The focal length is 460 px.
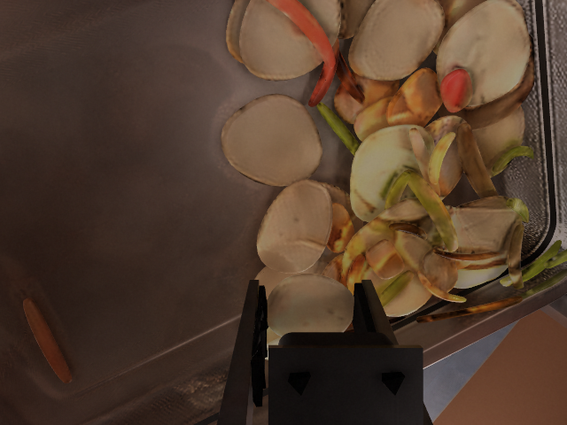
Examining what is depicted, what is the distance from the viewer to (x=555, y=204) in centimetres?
24.8

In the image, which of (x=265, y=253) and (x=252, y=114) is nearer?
(x=252, y=114)

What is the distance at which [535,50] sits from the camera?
21.4cm

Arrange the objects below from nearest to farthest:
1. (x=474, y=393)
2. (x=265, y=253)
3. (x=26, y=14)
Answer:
(x=26, y=14) → (x=265, y=253) → (x=474, y=393)

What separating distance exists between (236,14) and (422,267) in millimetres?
152

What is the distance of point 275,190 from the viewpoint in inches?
8.99

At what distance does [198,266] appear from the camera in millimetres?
232

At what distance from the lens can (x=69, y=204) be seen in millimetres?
203

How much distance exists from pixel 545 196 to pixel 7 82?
0.861 ft

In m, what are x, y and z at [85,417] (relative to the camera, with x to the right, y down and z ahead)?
(-0.107, 0.111, 0.249)

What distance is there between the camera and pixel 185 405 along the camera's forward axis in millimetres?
247

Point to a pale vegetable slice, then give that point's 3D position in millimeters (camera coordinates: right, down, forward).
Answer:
(480, 105), at (97, -52, 226)

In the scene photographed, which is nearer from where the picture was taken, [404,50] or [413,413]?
[413,413]

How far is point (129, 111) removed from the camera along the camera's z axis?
195 millimetres

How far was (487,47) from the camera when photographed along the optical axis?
0.687ft

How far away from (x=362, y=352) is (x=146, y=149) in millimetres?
153

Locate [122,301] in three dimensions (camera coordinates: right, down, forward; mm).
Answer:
(-79, 44, 228)

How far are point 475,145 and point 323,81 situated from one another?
7.9cm
